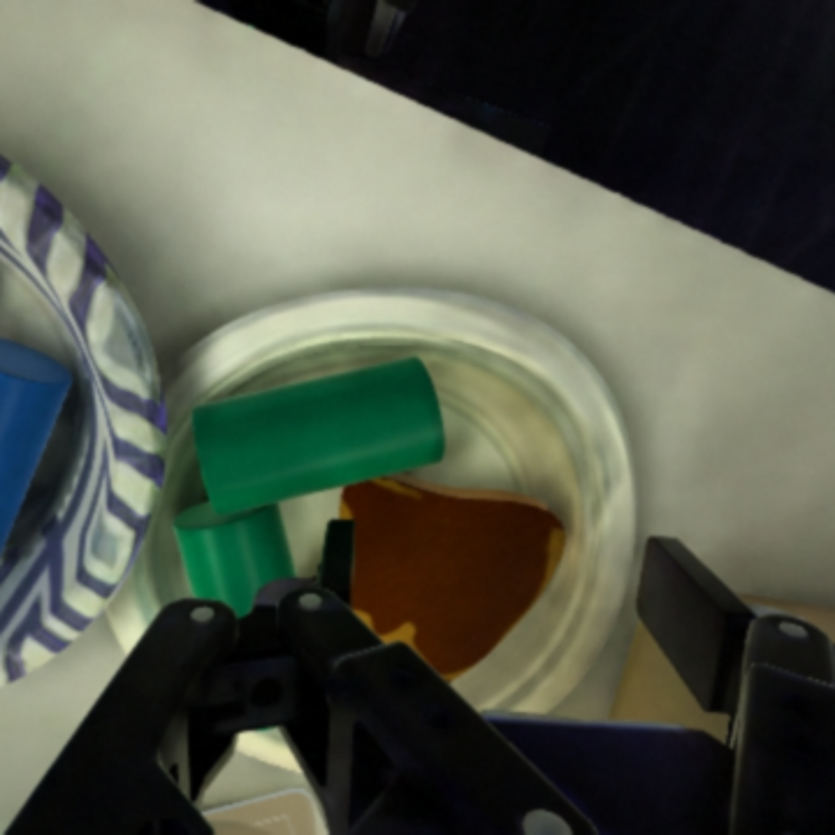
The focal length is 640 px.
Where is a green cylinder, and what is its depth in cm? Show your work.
Pixel: (351, 434)
Edge pixels: (199, 462), (440, 407)
Size in the image = sqrt((440 - 199)**2 + (462 - 407)**2) = 247 px
Real size ~ 6.0 cm
Distance from the camera = focal length * real size / size in the image = 640 * 6.0 / 247 = 15.5 cm
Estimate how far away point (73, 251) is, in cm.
13.6
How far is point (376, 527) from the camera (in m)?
0.181
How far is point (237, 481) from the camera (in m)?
0.154
